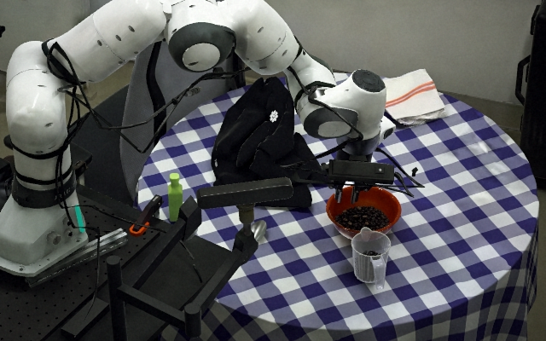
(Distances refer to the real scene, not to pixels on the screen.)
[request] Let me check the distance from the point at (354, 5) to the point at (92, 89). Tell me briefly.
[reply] About 0.91 metres, straight-line.
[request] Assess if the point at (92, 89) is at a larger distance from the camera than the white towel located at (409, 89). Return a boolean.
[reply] true
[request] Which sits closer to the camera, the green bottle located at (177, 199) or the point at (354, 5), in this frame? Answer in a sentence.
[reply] Pretty sure it's the green bottle located at (177, 199).
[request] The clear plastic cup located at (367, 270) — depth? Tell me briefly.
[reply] About 3.25 metres.
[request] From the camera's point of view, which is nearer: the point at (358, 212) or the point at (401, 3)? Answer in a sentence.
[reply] The point at (358, 212) sits closer.
